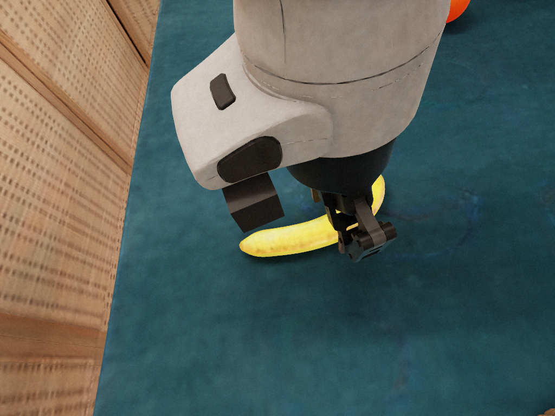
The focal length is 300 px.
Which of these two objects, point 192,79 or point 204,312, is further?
point 204,312

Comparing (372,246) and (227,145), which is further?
(372,246)

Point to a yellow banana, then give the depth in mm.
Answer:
(310, 239), 316 mm

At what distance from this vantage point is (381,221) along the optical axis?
214 mm

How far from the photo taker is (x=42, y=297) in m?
0.49

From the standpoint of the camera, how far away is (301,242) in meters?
0.32

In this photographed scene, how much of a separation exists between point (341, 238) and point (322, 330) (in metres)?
0.11

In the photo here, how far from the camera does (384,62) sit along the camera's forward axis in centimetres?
10.4

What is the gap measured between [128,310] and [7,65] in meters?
0.52

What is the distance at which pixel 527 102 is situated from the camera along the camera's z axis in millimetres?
386

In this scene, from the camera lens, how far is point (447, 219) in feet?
1.09

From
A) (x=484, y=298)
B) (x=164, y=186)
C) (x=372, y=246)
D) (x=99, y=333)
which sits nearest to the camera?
(x=372, y=246)

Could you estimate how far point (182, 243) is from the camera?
371mm

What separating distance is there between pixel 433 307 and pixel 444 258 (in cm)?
5.3

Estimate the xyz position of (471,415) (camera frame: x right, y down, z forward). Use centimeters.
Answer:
(16.4, 17.5, 25.4)

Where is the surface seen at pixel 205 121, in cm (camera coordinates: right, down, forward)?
(-3.4, -4.0, 14.0)

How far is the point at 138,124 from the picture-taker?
0.97 meters

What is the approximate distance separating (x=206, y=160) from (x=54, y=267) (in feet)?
1.78
